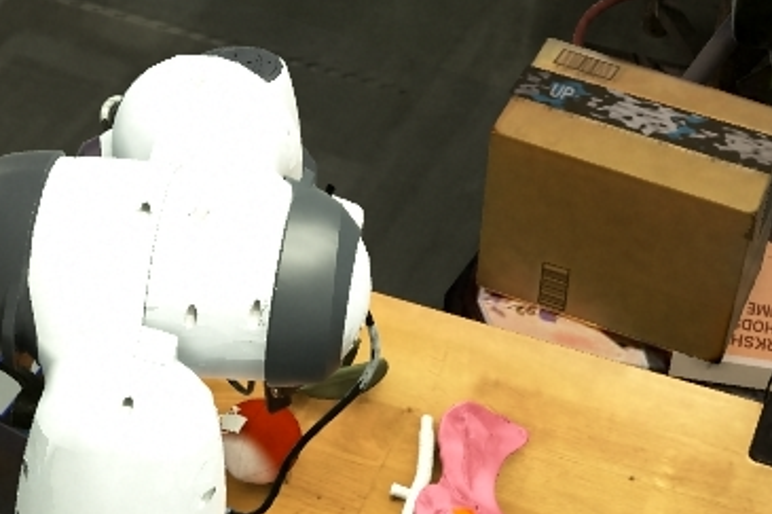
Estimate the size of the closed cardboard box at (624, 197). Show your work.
True size ≈ 35.8 cm
Opposite edges: (488, 155), (767, 242)
Size in pixels = √((767 − 488)² + (242 − 155)²) = 292 px
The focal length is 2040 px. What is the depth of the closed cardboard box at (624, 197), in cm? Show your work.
Depth = focal length × true size / size in pixels = 2040 × 35.8 / 292 = 250.1 cm
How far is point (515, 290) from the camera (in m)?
2.575
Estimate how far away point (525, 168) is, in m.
2.444
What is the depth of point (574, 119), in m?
2.458
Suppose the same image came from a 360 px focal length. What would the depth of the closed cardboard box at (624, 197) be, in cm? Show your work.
Depth = focal length × true size / size in pixels = 360 × 35.8 / 292 = 44.1 cm
